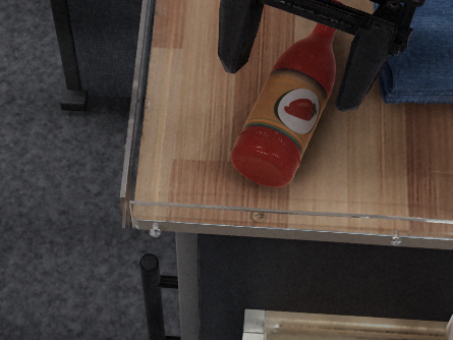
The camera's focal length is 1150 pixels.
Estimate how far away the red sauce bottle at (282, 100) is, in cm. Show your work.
Actual size ≈ 3.3 cm
Endpoints: (261, 91), (320, 116)
Size in the image = √((320 - 261)² + (116 - 91)²) = 64 px
Distance from the camera = focal length × actual size / size in the image = 1150 × 3.3 / 64 = 59.3 cm
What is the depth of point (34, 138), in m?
1.297
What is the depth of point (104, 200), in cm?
125.4
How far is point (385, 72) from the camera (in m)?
0.619
